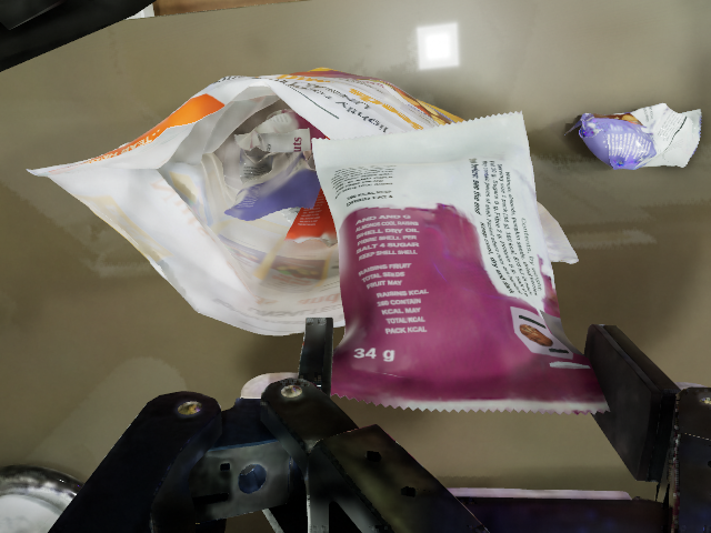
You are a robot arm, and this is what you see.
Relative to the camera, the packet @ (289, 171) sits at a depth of 0.46 meters.
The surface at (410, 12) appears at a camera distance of 0.50 meters.
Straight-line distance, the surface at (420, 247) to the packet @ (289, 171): 0.31 meters.
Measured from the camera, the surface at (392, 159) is 0.22 meters away.
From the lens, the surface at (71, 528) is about 0.08 meters away.
